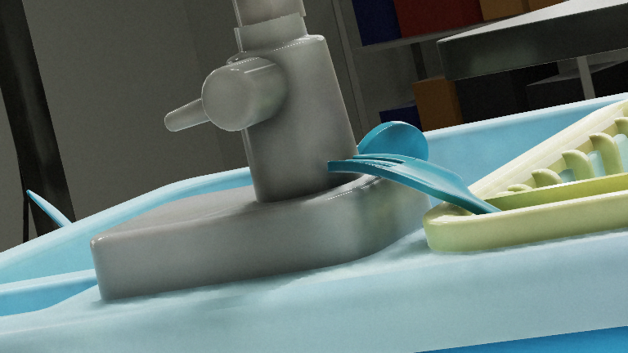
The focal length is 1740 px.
real distance point x=442, y=340 to the yellow green basket at x=537, y=169 - 4 inches
sensor-to-yellow green basket at x=537, y=169 distance - 18 inches
distance from camera to point x=32, y=288 - 21 inches
